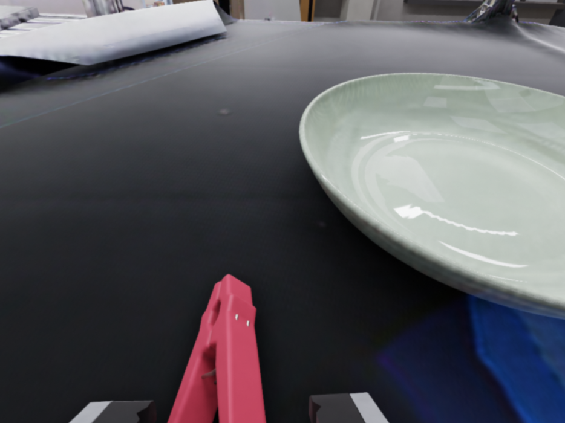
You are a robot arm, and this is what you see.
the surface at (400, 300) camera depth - 12.4 cm
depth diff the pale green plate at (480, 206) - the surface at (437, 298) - 4.2 cm
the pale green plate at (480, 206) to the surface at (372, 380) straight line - 11.6 cm
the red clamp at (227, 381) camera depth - 7.3 cm
